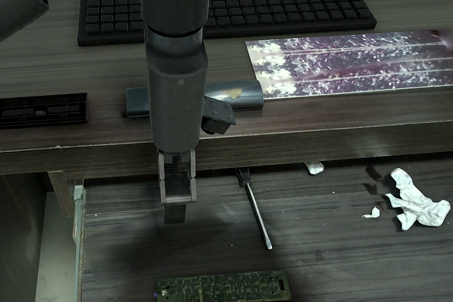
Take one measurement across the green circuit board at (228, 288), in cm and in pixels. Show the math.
Physical size ≈ 15.8 cm
Edges: (153, 294), (288, 284)
Apparent size = √((288 − 153)² + (294 − 284)²) = 135 px
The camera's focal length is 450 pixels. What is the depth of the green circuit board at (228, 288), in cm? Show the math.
Depth = focal length × physical size / apparent size = 450 × 15.8 / 135 = 52.7 cm
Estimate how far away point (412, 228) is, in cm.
58.6
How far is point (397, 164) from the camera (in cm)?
65.3
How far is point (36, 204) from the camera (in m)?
1.409
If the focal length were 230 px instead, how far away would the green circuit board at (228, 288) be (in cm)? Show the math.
Depth = focal length × physical size / apparent size = 230 × 15.8 / 135 = 26.9 cm
